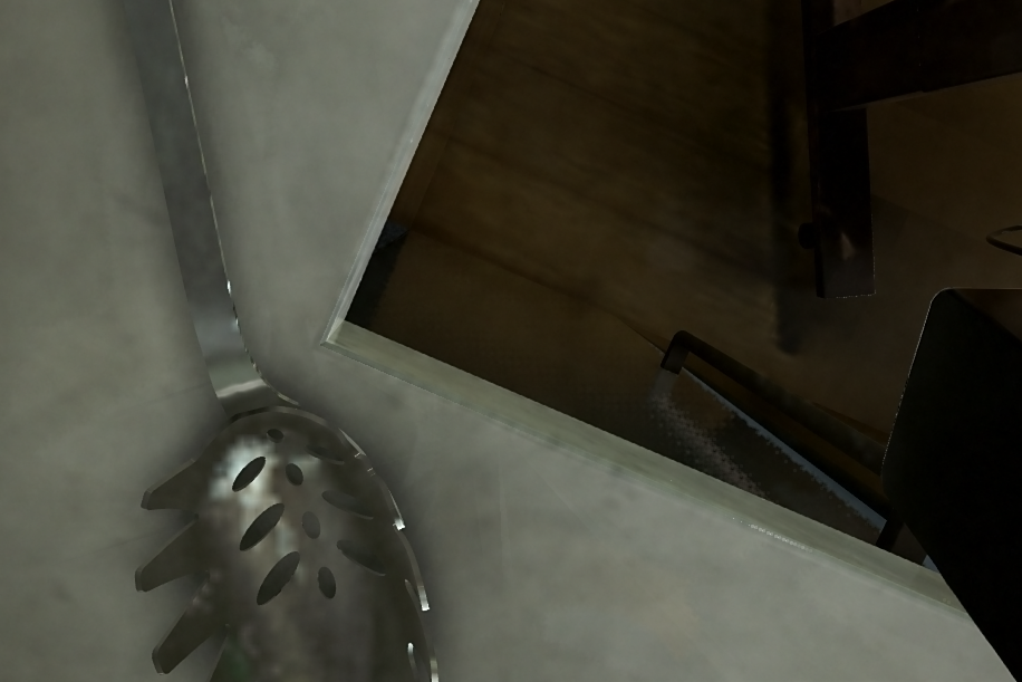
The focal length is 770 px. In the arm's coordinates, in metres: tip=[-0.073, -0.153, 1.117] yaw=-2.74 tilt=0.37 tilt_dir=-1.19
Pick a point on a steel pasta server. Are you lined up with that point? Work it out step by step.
Steel pasta server: pixel (374, 643)
Where the gripper would land: (448, 202)
Gap right in the image ≈ -0.017 m
Gap up in the image ≈ -0.101 m
Image right, in the arm's axes = (cos(yaw), sin(yaw)) = (cos(-2.74), sin(-2.74)) = (-0.920, -0.391)
Image up, in the arm's axes = (-sin(yaw), cos(yaw)) = (0.391, -0.920)
Move = gap right · image right + gap up · image up = -0.017 · (-0.920, -0.391) + (-0.101) · (0.391, -0.920) = (-0.024, 0.100) m
New position = tip + move = (-0.073, -0.153) + (-0.024, 0.100) = (-0.097, -0.053) m
Distance to move = √((-0.024)² + 0.100²) = 0.103 m
Lined up (within 0.02 m)? 0.103 ≥ 0.02, so no
